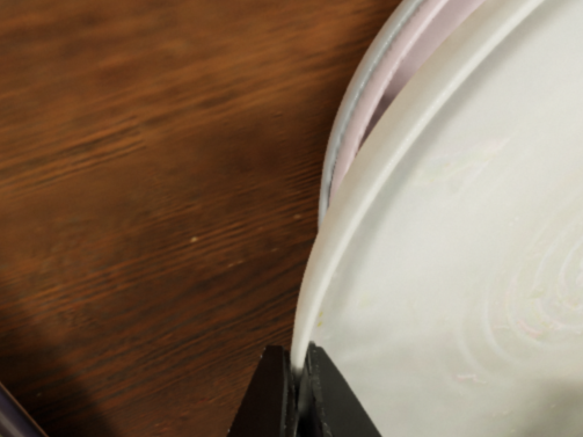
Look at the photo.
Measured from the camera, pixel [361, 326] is 0.13 m away.
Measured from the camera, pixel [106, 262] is 0.18 m away.
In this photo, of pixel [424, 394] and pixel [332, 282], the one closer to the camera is pixel [332, 282].
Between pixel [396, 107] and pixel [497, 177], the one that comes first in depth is pixel [396, 107].
